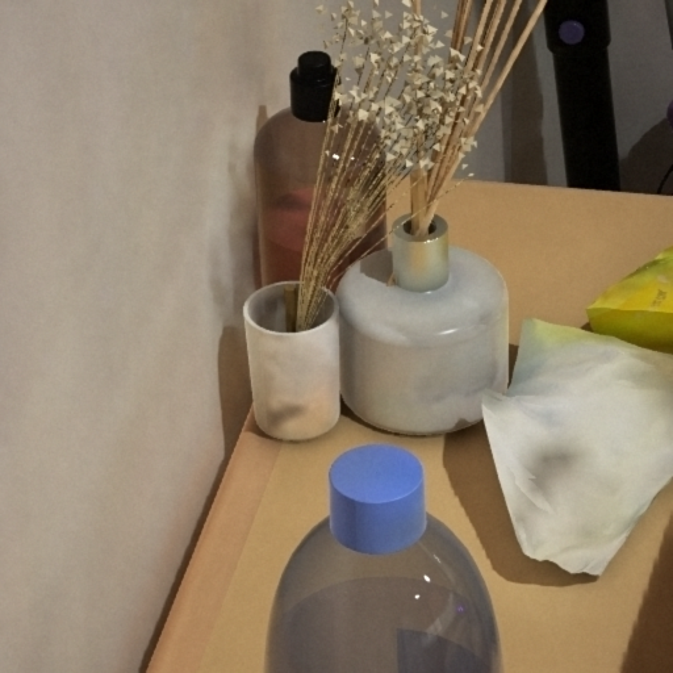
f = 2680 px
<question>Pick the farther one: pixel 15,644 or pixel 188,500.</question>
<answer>pixel 188,500</answer>
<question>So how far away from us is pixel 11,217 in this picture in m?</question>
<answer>0.97 m</answer>
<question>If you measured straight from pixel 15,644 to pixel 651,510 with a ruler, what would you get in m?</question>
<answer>0.35 m</answer>
